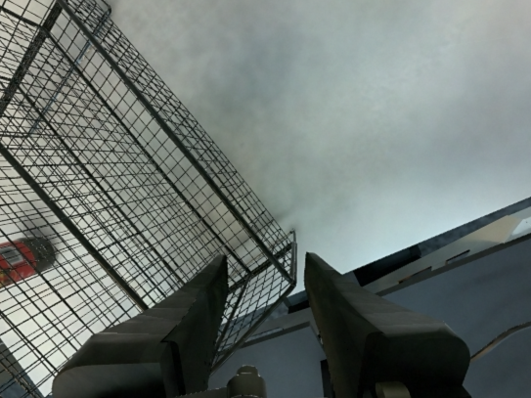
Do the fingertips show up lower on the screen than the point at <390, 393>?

No

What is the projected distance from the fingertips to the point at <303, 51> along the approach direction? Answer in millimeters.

~150 millimeters

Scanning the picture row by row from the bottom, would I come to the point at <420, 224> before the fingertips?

No

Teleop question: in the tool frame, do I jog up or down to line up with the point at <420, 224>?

Down

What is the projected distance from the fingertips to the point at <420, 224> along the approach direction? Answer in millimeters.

~105 millimeters

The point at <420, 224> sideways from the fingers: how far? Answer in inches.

Right by 7.2 inches

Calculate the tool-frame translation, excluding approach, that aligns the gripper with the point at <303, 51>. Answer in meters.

Right by 0.045 meters; up by 0.169 meters

